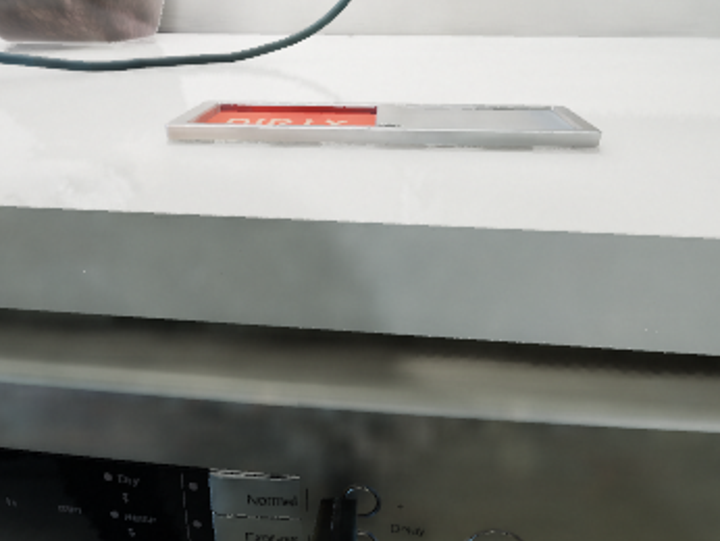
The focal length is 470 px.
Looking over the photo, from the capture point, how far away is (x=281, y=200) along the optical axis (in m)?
0.140

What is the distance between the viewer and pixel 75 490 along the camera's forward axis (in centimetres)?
16.5

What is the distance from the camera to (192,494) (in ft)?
0.523

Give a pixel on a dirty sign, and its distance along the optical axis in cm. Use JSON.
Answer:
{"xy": [435, 119], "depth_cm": 19.8}

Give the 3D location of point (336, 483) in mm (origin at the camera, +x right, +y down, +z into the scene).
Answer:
(-7, 63, 152)

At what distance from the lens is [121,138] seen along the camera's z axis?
0.196m

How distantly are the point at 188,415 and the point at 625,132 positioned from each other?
0.208 meters

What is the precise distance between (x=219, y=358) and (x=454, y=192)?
0.305ft

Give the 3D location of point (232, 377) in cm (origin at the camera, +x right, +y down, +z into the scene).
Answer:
(-3.9, 3.1, 15.1)

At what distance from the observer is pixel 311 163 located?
16.8 cm

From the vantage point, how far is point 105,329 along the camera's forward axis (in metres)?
0.169

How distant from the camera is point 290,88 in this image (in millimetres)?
290

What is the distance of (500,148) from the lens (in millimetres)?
181

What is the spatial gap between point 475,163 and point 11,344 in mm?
173

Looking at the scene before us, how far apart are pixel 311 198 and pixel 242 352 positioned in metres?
0.057
